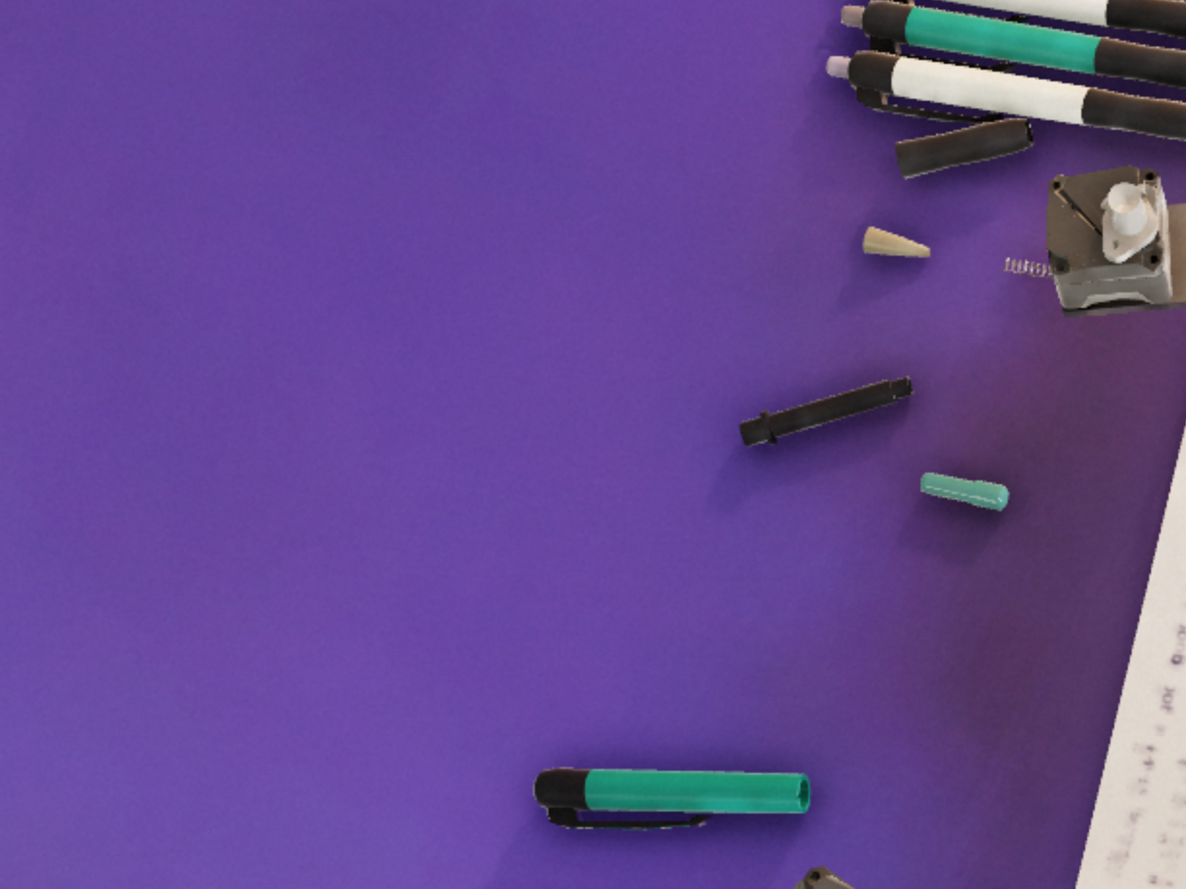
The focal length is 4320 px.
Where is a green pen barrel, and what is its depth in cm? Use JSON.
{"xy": [632, 791], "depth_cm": 120.3}
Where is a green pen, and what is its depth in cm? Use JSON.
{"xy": [1051, 45], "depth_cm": 126.2}
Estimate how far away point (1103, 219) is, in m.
0.963
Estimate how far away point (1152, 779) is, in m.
1.164
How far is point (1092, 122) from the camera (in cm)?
125.2
